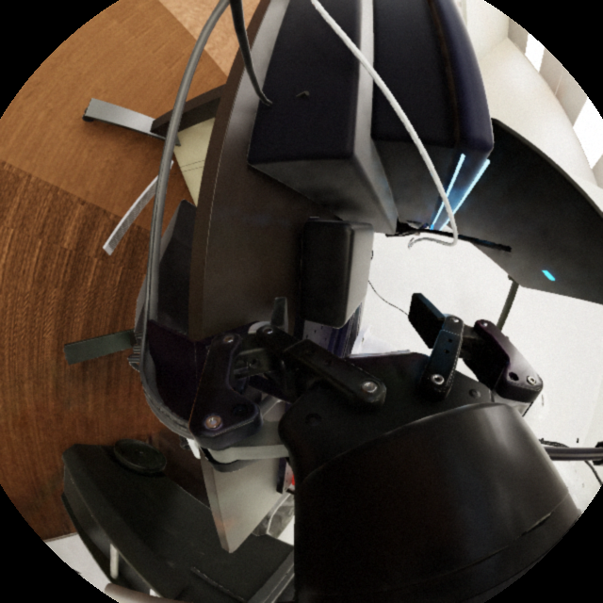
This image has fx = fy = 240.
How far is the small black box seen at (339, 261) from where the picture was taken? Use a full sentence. The range from the camera to the small black box seen at (339, 261) is 8.2 in.
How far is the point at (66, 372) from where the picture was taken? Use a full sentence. The range from the camera to the point at (66, 372) is 21.0 in.
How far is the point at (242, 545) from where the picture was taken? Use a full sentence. The range from the camera to the point at (242, 545) is 18.0 in.
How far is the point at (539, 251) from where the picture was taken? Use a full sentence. The range from the camera to the point at (539, 251) is 7.4 in.
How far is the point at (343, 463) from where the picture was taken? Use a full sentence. The range from the camera to the point at (343, 463) is 1.6 in.
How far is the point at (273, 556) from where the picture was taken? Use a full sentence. The range from the camera to the point at (273, 556) is 17.4 in.
